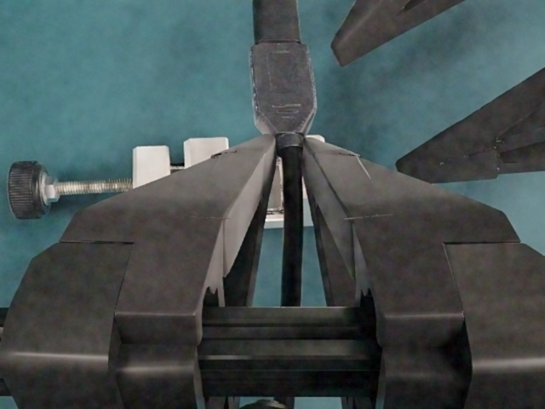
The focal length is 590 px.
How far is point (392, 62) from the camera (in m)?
0.256
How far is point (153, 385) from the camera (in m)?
0.081
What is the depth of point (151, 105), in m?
0.231
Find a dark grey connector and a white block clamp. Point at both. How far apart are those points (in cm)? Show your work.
Dark grey connector: at (291, 86), depth ≈ 16.6 cm
White block clamp: at (37, 195), depth ≈ 18.3 cm
Offset across the image ≈ 8.4 cm
Depth offset = 18.3 − 16.6 = 1.7 cm
Distance = √(offset across the image² + depth offset²) = √(8.4² + 1.7²) = 8.6 cm
